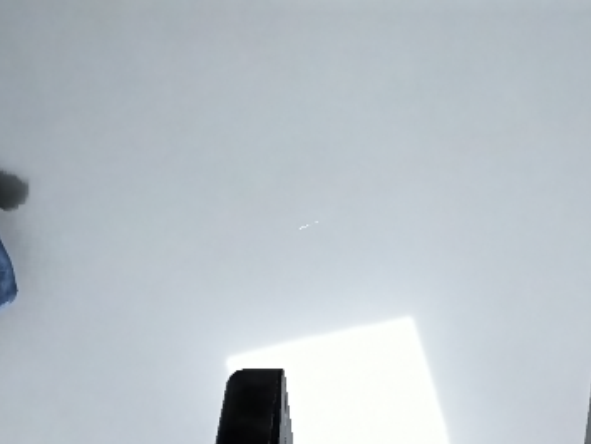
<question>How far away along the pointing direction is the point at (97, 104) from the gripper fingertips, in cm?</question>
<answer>I'd say 15.2 centimeters.</answer>
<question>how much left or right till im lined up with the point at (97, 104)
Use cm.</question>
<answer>Should be 8.6 centimeters left.</answer>
